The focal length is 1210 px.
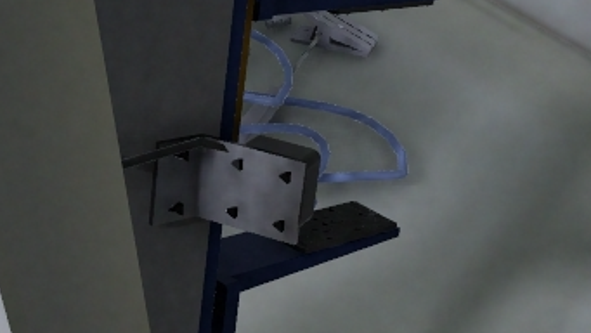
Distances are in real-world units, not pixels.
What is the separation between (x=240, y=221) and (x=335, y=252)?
0.086 metres

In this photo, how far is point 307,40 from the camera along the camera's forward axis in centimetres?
81.0

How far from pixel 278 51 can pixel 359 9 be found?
1.081ft

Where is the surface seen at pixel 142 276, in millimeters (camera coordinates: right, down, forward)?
(-48, 34, 380)

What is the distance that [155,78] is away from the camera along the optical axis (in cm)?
35.6

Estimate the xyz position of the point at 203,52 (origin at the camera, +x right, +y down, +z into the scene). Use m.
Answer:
(-0.028, -0.034, 0.365)

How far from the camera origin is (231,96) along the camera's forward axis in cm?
37.9

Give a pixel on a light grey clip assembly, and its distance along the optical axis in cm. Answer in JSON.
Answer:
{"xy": [352, 40], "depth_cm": 79.4}

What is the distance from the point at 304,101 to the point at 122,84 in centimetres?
38.8

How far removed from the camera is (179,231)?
38.4 cm

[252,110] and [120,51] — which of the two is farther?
[252,110]

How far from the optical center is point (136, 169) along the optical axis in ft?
1.190

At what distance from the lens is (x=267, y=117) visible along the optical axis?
2.411 ft

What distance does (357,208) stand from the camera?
48.7 cm

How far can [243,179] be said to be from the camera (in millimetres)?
373

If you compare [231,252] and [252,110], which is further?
[252,110]

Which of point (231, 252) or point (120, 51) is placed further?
point (231, 252)

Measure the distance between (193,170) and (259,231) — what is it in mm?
28
